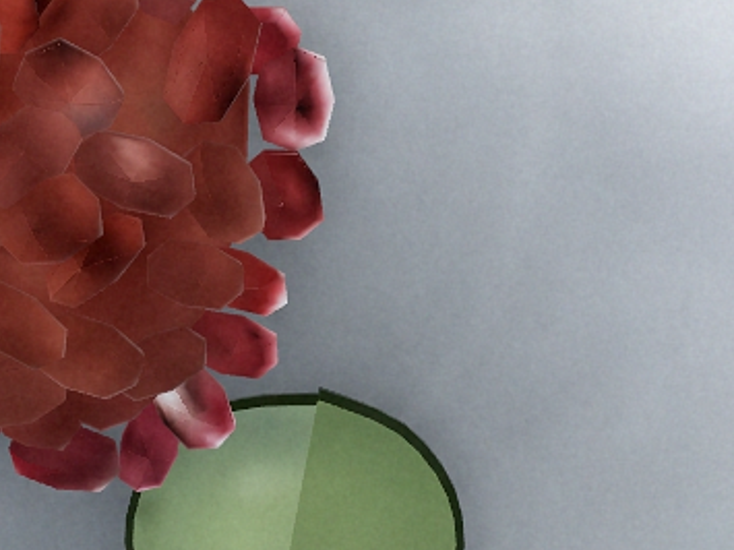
Question: Please verify whether the lens is less than 7 cm from the spot at (563, 497). Return a boolean.
Answer: False

Question: what is distance of the spot at (170, 222) to the camera
Tell me briefly.
Answer: Roughly 10.8 cm.

Question: Is the spot at (220, 542) located more distant from the camera compared to the spot at (178, 60)? Return a boolean.
Answer: True

Question: Please tell me the depth of the spot at (493, 536) as seen from the camera. Answer in a sentence.
Answer: I'd say 13.4 cm.

